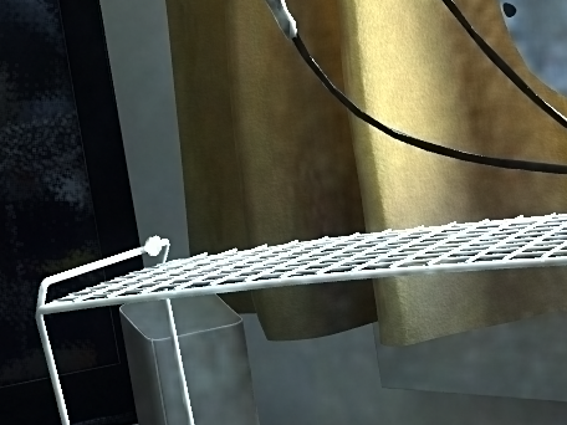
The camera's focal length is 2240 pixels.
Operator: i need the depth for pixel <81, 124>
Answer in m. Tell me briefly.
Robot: Approximately 2.28 m.
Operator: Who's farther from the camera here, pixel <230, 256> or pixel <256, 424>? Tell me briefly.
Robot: pixel <256, 424>
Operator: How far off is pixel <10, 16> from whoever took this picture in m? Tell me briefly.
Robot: Around 2.26 m.
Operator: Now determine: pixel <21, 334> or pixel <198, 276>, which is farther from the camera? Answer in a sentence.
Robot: Pixel <21, 334> is the more distant one.
